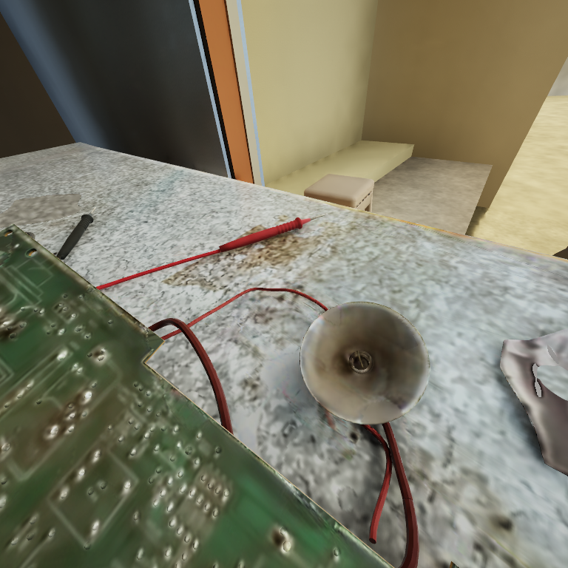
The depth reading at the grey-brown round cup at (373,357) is 12.4 centimetres.
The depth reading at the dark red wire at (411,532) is 8.1 centimetres.
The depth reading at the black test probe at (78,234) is 28.4 centimetres.
